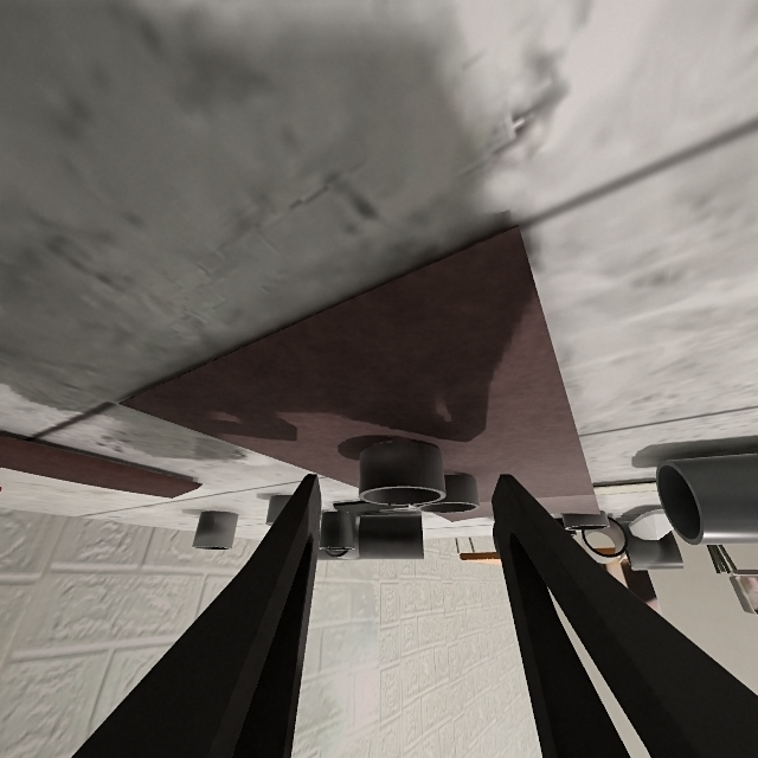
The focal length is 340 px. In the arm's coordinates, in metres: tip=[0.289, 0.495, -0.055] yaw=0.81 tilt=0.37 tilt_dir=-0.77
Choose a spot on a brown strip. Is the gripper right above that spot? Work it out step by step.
Brown strip: at (75, 464)
Where the gripper would land: (405, 442)
Error right in the image ≈ -0.122 m
Error up in the image ≈ -0.021 m
Image right, in the arm's axes = (cos(yaw), sin(yaw)) = (cos(0.81), sin(0.81)) = (0.689, 0.724)
Image up, in the arm's axes = (-sin(yaw), cos(yaw)) = (-0.724, 0.689)
Move = error right × image right + error up × image up = -0.122 × (0.689, 0.724) + (-0.021) × (-0.724, 0.689) = (-0.069, -0.103) m
Target = tip + move = (0.289, 0.495) + (-0.069, -0.103) = (0.220, 0.392) m
Length of the move = √((-0.069)² + (-0.103)²) = 0.124 m
Lined up (within 0.02 m)? 0.124 ≥ 0.02, so no
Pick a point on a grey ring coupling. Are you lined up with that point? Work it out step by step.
Grey ring coupling: at (418, 467)
Where the gripper would land: (405, 442)
Error right in the image ≈ 0.004 m
Error up in the image ≈ 0.001 m
Image right, in the arm's axes = (cos(yaw), sin(yaw)) = (cos(0.81), sin(0.81)) = (0.689, 0.724)
Image up, in the arm's axes = (-sin(yaw), cos(yaw)) = (-0.724, 0.689)
Move = error right × image right + error up × image up = 0.004 × (0.689, 0.724) + 0.001 × (-0.724, 0.689) = (0.002, 0.004) m
Target = tip + move = (0.289, 0.495) + (0.002, 0.004) = (0.291, 0.499) m
Length of the move = √(0.002² + 0.004²) = 0.004 m
Lined up (within 0.02 m)? 0.004 < 0.02, so yes
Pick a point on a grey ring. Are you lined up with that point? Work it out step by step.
Grey ring: at (216, 527)
Where the gripper would land: (405, 442)
Error right in the image ≈ -0.117 m
Error up in the image ≈ -0.141 m
Image right, in the arm's axes = (cos(yaw), sin(yaw)) = (cos(0.81), sin(0.81)) = (0.689, 0.724)
Image up, in the arm's axes = (-sin(yaw), cos(yaw)) = (-0.724, 0.689)
Move = error right × image right + error up × image up = -0.117 × (0.689, 0.724) + (-0.141) × (-0.724, 0.689) = (0.021, -0.182) m
Target = tip + move = (0.289, 0.495) + (0.021, -0.182) = (0.310, 0.313) m
Length of the move = √(0.021² + (-0.182)²) = 0.183 m
Lined up (within 0.02 m)? 0.183 ≥ 0.02, so no
